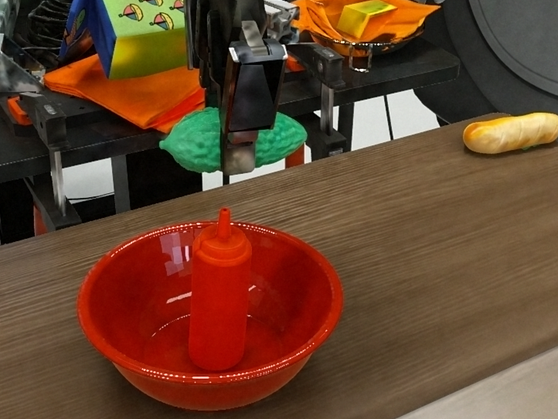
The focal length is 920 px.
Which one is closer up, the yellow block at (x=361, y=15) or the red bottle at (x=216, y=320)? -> The red bottle.
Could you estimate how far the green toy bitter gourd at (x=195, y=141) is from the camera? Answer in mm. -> 577 millimetres.
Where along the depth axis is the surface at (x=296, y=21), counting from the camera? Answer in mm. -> 987 millimetres.
